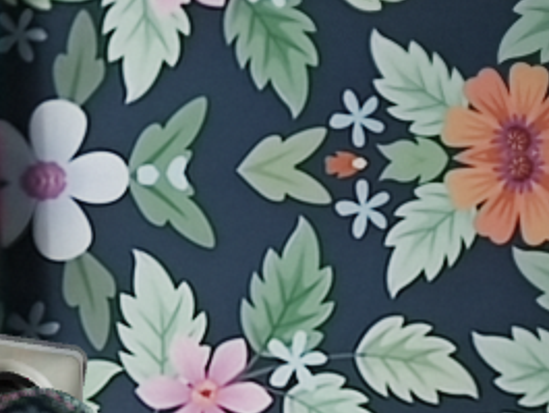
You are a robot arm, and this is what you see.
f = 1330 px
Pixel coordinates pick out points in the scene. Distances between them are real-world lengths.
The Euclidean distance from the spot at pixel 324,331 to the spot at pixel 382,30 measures 0.176 m.
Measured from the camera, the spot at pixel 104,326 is 0.743 m away.
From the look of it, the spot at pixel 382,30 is 0.765 m from the camera.
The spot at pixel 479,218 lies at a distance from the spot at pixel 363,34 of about 0.126 m.
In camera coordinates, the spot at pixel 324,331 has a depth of 0.750 m.
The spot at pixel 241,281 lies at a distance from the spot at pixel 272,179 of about 0.060 m.
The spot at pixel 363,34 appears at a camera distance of 0.764 m.
